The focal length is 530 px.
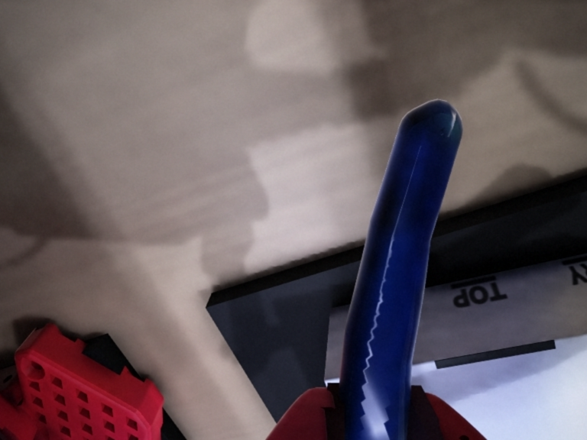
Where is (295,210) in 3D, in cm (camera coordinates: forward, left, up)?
(17.4, -0.1, 0.3)

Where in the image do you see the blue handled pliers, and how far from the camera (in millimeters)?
(383, 308), 89 millimeters

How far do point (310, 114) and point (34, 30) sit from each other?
8.6 cm

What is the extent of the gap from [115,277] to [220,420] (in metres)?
0.08

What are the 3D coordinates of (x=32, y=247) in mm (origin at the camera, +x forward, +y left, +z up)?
(194, 96, -10)

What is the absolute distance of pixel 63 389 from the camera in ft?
0.65

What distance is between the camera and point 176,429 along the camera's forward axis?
9.01 inches

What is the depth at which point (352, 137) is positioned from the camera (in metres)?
0.16

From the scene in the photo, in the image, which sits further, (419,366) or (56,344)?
(56,344)

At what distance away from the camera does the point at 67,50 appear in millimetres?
158

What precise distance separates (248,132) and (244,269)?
5.1cm

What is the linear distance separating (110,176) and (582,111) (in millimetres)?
145

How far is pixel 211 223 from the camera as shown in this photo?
0.590 ft

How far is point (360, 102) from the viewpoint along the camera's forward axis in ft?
0.51

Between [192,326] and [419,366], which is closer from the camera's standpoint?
[419,366]

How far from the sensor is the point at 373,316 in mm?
90

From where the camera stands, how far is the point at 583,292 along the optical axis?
146 millimetres

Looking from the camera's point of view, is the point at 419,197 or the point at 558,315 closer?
the point at 419,197
